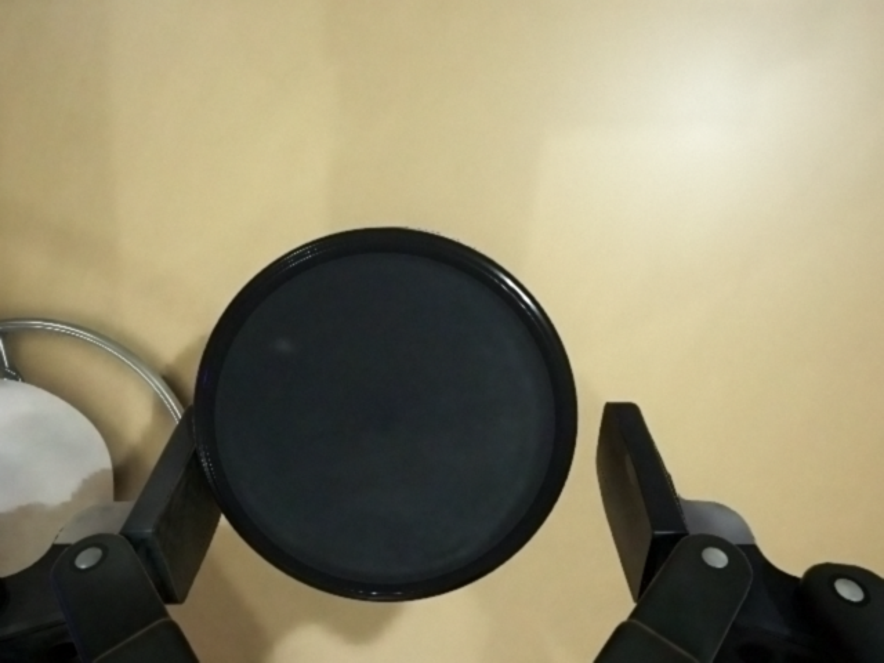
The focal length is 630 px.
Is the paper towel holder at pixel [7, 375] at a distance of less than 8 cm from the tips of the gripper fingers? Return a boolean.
False
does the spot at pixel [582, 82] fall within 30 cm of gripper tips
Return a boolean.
True
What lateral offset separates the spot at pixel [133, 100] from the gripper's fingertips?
Left 10.7 cm
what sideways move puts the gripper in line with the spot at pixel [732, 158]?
Right 11.5 cm
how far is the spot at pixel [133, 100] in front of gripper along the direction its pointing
11.9 cm
